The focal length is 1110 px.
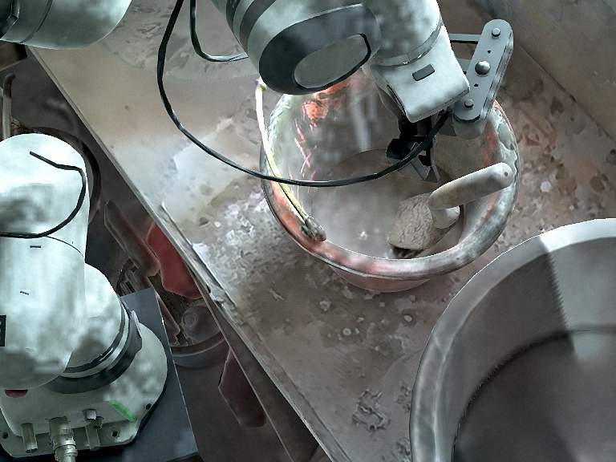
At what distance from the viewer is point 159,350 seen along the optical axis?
4.441 feet

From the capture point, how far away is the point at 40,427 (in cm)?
130.5

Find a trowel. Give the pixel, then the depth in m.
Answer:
(433,214), 1.329 m

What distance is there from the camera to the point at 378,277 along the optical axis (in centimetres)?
121.5

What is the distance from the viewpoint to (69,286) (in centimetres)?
102.8

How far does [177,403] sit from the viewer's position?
1.35 metres

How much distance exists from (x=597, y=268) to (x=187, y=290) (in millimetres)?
1073

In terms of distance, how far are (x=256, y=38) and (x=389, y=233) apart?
48.7cm

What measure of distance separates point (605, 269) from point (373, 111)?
1.158 feet

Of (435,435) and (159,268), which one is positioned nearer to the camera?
(435,435)

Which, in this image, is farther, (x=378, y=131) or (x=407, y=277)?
(x=378, y=131)

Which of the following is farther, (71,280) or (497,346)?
(497,346)

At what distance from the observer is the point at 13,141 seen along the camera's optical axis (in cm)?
106.7

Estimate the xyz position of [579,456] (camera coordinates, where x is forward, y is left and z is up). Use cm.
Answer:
(128.3, -31.4, -26.1)

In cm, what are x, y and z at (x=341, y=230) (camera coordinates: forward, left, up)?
(140.4, -4.2, 0.1)

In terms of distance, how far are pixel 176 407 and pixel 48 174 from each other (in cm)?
41.7

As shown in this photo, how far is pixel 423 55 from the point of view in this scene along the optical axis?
102.7 cm

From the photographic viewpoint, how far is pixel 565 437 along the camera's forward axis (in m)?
1.29
